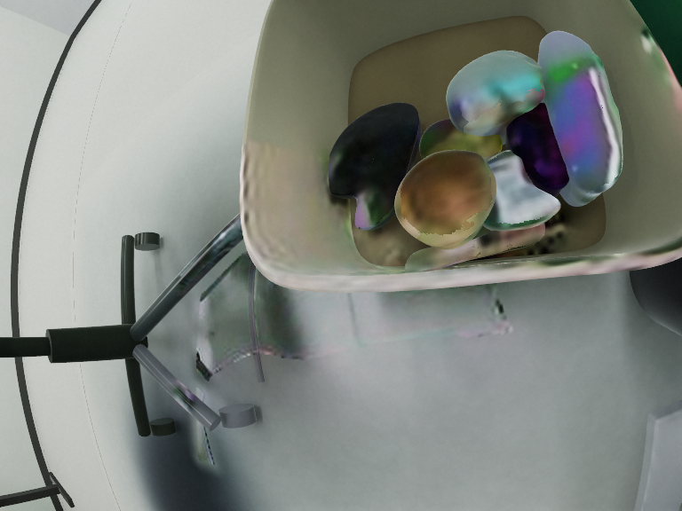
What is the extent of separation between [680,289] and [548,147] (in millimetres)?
153

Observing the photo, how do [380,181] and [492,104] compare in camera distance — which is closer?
[492,104]

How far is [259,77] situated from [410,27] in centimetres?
17.1

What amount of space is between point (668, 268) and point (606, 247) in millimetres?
76

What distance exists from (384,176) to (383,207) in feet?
0.071

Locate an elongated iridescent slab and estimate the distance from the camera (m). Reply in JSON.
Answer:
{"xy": [571, 64], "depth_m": 0.127}

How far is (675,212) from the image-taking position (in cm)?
9.2

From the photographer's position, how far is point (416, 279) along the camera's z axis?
12.3 centimetres

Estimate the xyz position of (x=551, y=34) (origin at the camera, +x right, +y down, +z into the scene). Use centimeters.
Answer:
(13.6, -14.4, 13.8)

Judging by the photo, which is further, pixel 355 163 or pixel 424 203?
pixel 355 163

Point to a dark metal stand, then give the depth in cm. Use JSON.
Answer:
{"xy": [108, 347], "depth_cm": 38.0}

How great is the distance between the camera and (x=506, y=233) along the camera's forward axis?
190 millimetres

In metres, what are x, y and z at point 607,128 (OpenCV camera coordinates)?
(0.140, -0.067, 0.116)

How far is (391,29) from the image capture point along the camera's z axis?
24.7 centimetres

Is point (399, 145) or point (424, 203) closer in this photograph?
point (424, 203)

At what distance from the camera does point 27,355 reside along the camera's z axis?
26.7 cm

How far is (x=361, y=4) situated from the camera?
0.713ft

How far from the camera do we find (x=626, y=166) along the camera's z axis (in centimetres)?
13.9

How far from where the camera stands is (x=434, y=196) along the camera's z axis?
0.165 meters
